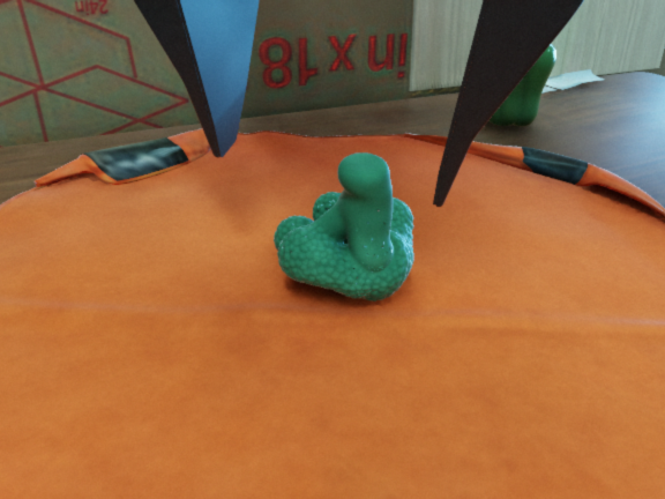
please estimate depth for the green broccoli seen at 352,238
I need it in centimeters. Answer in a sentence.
I'd say 16.8 cm.
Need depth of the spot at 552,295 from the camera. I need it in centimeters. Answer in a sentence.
It's 19.0 cm away.
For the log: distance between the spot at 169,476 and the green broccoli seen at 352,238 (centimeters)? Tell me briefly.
approx 8.4 cm
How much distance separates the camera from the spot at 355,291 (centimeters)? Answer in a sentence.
I'd estimate 17.2 cm.
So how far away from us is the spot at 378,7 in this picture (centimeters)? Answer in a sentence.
I'd estimate 35.4 cm.
